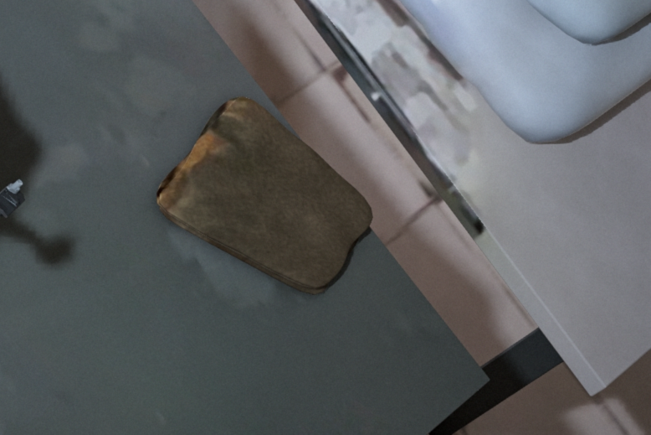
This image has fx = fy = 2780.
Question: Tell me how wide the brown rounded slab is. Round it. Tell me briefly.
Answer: Around 25 cm, I'd say.

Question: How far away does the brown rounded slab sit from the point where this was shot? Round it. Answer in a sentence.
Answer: It's about 367 cm away.

